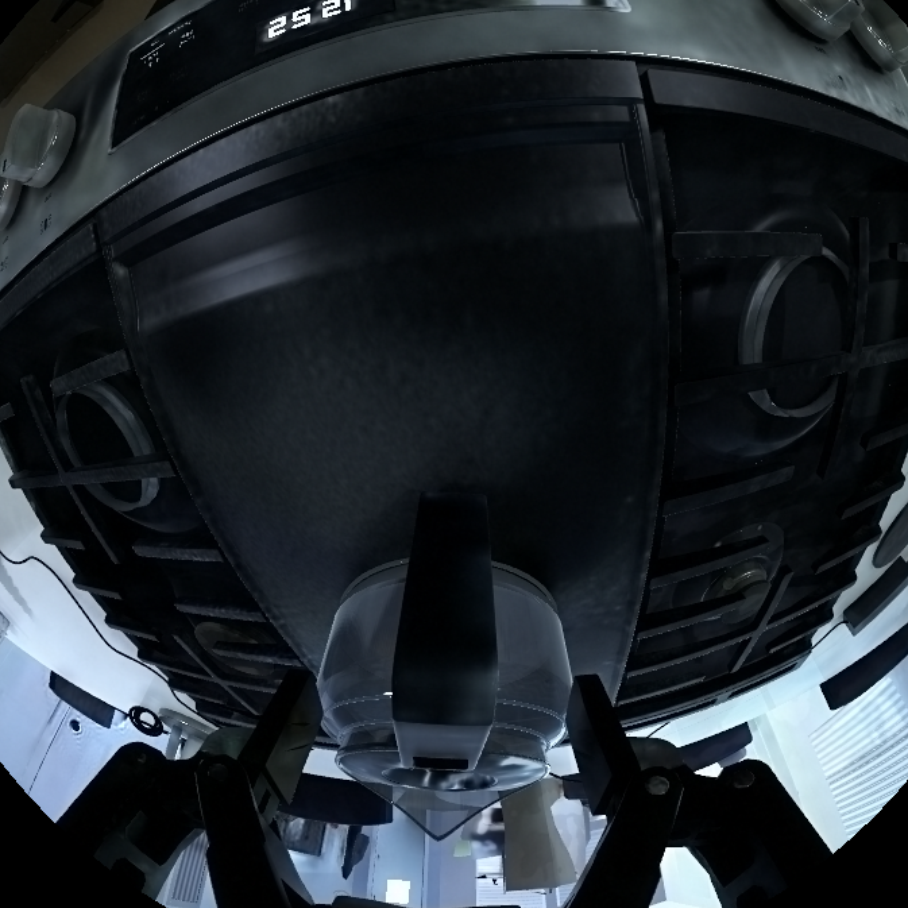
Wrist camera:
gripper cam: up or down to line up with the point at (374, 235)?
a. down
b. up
b.
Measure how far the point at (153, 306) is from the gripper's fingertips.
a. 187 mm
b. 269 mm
a.
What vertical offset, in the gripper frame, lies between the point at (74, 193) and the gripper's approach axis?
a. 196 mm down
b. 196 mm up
b.
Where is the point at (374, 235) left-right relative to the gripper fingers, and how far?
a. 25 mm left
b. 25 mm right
a.
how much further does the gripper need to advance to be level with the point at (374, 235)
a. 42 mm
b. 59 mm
a.
